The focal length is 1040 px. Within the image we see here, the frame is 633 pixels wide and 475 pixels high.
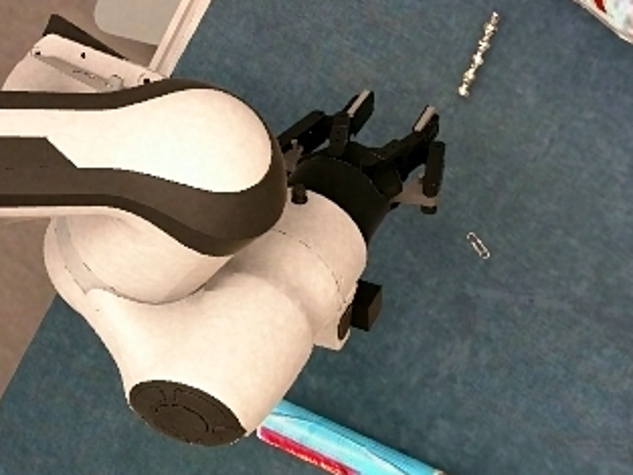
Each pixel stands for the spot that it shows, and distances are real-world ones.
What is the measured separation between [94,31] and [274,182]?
59.14 inches

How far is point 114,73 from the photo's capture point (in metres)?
1.09

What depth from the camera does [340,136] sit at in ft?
2.58

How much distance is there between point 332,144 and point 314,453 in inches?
14.10

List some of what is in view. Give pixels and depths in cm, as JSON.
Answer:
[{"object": "light blue roll", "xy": [344, 453], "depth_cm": 99.2}]

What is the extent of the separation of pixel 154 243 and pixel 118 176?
0.05 metres

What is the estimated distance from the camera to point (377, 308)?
2.524 ft

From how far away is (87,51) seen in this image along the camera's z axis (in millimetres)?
1096

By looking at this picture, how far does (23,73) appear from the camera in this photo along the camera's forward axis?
1.05 m

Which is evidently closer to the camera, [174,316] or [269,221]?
[269,221]

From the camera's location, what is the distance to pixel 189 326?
0.61m

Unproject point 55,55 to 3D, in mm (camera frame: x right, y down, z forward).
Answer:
(-269, -188, 1110)

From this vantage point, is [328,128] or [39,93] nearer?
[39,93]

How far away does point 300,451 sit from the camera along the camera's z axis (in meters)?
1.01

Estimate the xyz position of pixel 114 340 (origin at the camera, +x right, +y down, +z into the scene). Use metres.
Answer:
(-0.118, 0.061, 0.615)

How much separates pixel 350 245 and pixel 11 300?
1552 millimetres

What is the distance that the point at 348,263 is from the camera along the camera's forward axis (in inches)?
27.05

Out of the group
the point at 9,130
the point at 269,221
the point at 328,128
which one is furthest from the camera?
the point at 328,128
